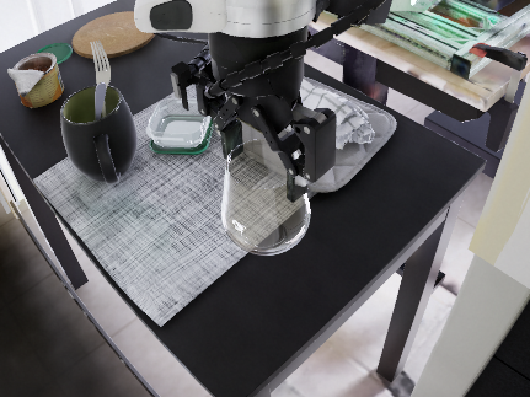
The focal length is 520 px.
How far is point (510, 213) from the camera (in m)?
0.264
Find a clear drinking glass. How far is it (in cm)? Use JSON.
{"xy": [256, 204], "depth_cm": 45.7}
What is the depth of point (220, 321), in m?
0.531
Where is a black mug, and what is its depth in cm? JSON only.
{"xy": [116, 143], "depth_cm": 63.0}
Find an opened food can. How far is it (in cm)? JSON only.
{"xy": [37, 96], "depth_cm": 78.0}
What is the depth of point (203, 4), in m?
0.325
